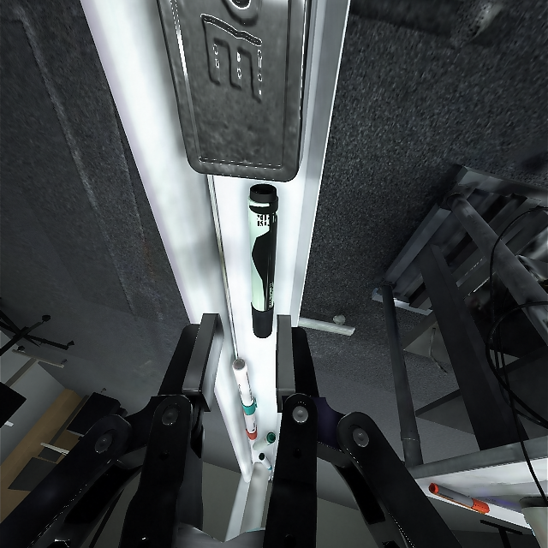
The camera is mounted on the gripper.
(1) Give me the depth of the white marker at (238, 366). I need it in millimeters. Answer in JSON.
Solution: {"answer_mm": 275}
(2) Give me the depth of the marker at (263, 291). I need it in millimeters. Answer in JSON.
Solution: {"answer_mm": 173}
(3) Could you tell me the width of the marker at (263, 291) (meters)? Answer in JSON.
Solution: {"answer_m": 0.017}
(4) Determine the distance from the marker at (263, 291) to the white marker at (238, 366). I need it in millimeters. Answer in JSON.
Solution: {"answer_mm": 142}
